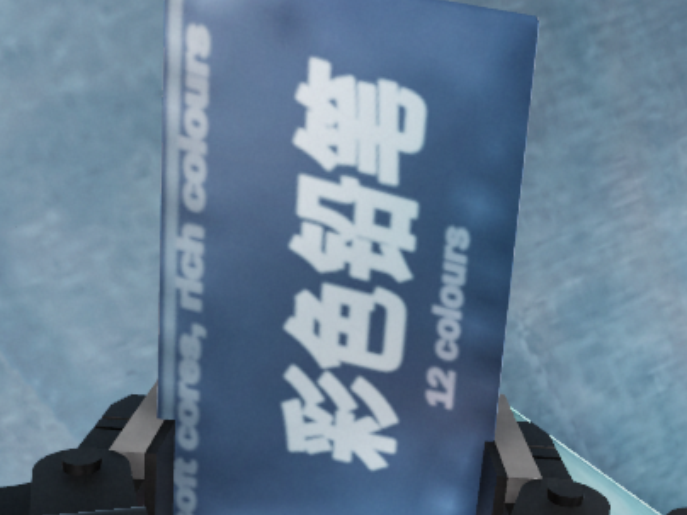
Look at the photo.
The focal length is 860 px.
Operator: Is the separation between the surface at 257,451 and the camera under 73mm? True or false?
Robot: false
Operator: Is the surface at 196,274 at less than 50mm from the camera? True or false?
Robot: false
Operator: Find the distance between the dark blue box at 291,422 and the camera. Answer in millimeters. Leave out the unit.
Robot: 131
